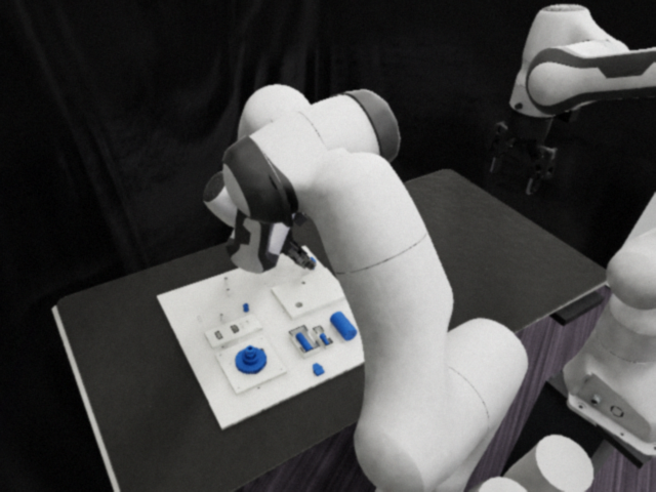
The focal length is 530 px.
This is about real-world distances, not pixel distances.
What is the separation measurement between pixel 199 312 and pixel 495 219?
2.802 feet

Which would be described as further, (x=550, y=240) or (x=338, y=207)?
(x=550, y=240)

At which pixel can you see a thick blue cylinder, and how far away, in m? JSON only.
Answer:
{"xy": [345, 324], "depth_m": 1.106}

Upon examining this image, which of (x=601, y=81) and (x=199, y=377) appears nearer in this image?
(x=601, y=81)

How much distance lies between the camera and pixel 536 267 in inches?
52.68

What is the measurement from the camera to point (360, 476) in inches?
65.54

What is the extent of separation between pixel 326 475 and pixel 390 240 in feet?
4.447

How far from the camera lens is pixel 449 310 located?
551 millimetres

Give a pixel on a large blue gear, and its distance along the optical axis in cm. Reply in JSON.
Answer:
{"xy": [252, 365], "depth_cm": 103.0}

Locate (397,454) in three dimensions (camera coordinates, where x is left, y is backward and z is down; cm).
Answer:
(-6.7, -51.4, 20.3)

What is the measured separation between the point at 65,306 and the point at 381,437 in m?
0.902

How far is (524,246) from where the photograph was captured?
140.2 centimetres

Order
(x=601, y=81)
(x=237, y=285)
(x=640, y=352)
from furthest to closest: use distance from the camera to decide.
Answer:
(x=237, y=285)
(x=640, y=352)
(x=601, y=81)

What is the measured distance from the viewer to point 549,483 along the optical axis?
3.017 feet

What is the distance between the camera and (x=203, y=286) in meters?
1.225

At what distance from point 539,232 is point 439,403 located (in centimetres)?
105.7

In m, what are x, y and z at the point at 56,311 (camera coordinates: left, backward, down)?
(0.595, -1.159, 0.143)

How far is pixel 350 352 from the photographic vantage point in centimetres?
109.1

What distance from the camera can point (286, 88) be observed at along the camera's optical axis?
26.72 inches
